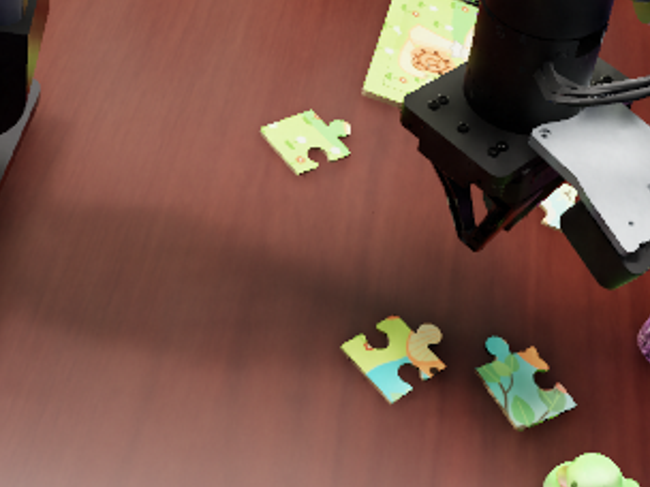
<question>does the spot at pixel (424, 419) sit further than 20 inches away from the lens
Return a boolean.</question>
<answer>True</answer>
<question>nearer the camera? the spot at pixel (249, 347) or the spot at pixel (306, 60)</question>
<answer>The spot at pixel (249, 347).</answer>
<question>How far are the spot at pixel (242, 447) and the spot at pixel (629, 453) from each other? Roughly is fine.</question>
<answer>8 inches.</answer>
